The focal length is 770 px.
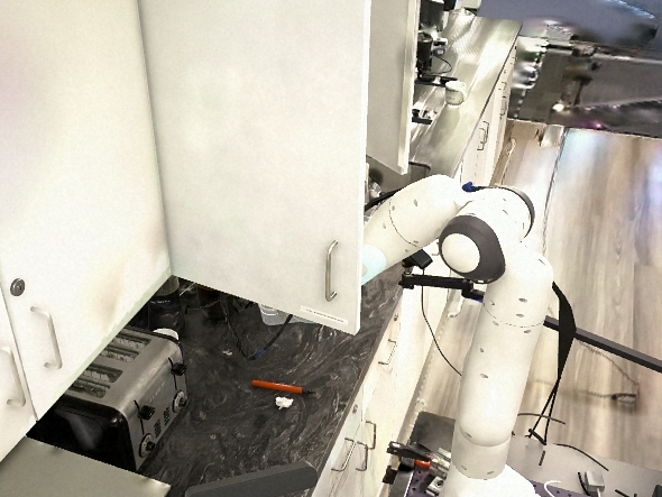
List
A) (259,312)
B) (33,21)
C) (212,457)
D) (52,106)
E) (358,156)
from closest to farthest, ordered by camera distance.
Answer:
1. (33,21)
2. (52,106)
3. (358,156)
4. (212,457)
5. (259,312)

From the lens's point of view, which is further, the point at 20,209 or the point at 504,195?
the point at 504,195

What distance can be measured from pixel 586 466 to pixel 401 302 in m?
0.73

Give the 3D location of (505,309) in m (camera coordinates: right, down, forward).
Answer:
(0.293, 0.102, 1.293)

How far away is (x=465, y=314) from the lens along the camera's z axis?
3.55m

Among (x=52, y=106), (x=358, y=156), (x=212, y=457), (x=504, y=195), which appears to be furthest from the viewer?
(x=212, y=457)

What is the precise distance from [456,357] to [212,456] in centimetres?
179.9

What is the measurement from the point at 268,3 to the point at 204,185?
35.2cm

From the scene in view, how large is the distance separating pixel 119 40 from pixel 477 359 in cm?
79.6

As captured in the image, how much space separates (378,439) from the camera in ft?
7.79

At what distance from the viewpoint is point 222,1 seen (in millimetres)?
1113

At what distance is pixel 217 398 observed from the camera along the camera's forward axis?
1.83m

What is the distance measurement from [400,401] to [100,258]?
1632 millimetres

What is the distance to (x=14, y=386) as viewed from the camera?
107.3 cm

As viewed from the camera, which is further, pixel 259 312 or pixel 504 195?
pixel 259 312

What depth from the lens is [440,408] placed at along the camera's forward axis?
9.957 feet

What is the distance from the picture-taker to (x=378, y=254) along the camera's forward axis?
4.542 ft

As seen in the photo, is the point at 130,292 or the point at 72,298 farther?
the point at 130,292

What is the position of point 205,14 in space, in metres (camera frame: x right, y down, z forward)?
(-0.184, -0.345, 1.137)

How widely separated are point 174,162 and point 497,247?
558mm

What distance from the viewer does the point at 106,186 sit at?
119.7 cm

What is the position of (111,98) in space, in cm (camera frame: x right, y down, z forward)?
(-33.1, -22.7, 116.7)

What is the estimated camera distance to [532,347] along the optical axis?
1.34 meters
